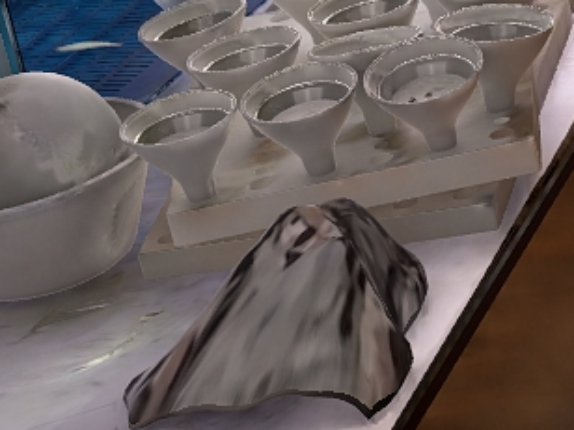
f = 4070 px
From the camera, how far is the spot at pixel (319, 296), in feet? 12.1 feet
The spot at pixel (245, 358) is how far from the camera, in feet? 12.1 feet
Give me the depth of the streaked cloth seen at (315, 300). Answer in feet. 12.1 feet
